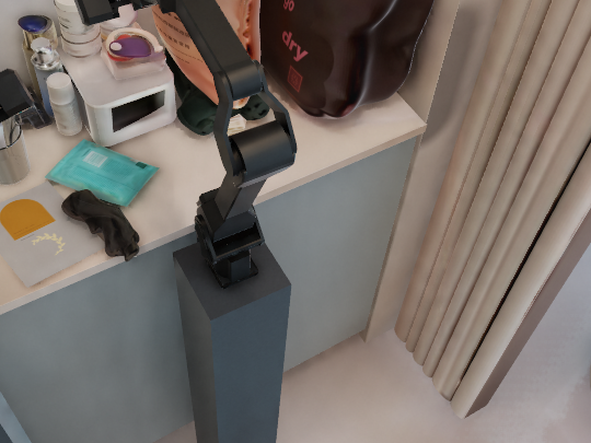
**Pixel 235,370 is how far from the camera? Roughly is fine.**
around 1.3 meters

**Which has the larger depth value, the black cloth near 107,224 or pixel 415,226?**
pixel 415,226

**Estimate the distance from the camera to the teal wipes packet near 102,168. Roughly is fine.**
around 1.3 meters

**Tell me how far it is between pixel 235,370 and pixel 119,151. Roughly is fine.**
around 0.4 meters

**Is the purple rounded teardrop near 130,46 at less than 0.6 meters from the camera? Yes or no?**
no

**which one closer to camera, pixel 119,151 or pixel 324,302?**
pixel 119,151

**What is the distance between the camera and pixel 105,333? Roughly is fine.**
around 1.4 meters

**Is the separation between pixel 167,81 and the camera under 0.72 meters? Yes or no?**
no

